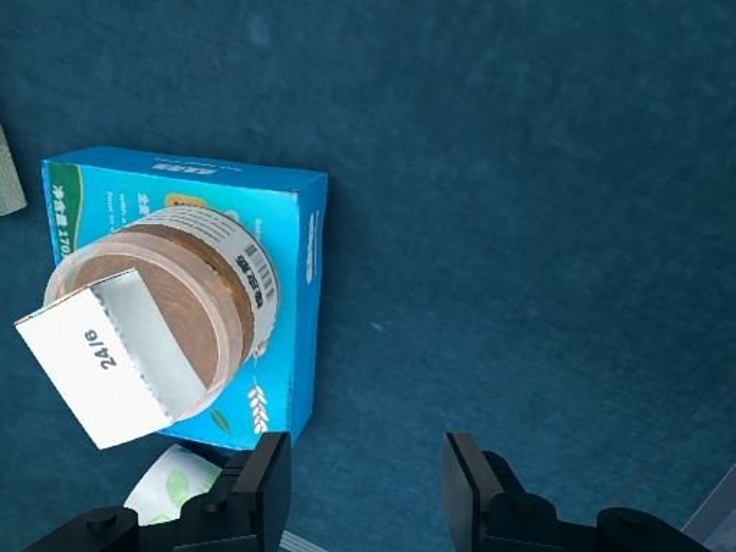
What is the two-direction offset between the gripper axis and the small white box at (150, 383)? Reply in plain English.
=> Depth aside, aligning with the small white box at (150, 383) needs a move of 78 millimetres to the left and 8 millimetres up.
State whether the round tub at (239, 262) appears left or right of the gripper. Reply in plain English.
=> To grasp the round tub at (239, 262), the jaws have to slide left.
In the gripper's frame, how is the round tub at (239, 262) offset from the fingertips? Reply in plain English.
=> The fingertips will meet the round tub at (239, 262) after a gripper-frame move of 55 millimetres to the left, 50 millimetres up and 102 millimetres forward.
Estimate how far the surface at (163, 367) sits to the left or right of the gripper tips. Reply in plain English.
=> Measured sideways from the fingers, the position of the surface at (163, 367) is 77 millimetres to the left.
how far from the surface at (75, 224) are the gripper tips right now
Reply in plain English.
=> Measured from the fingertips, the surface at (75, 224) is 223 millimetres away.
